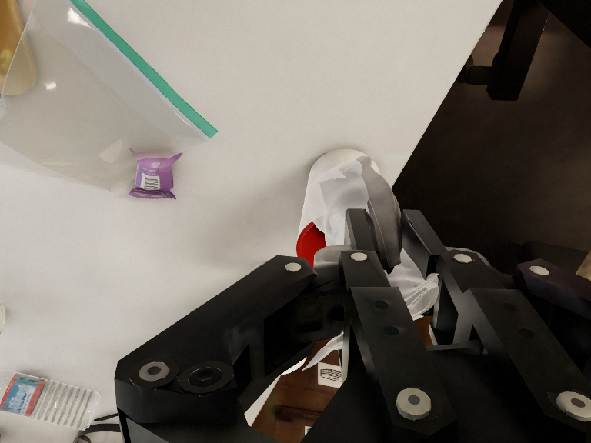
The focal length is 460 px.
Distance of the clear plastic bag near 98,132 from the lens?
roughly 42.3 centimetres
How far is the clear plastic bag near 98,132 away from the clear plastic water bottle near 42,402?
roughly 53.5 centimetres
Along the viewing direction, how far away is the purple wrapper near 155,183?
roughly 48.3 centimetres
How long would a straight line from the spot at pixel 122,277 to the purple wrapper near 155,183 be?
roughly 18.3 centimetres
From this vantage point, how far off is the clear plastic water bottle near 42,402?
roughly 73.9 centimetres
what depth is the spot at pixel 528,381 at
roughly 7.9 centimetres
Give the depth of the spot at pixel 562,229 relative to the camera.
roughly 166.8 centimetres
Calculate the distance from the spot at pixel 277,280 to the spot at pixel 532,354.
roughly 5.7 centimetres
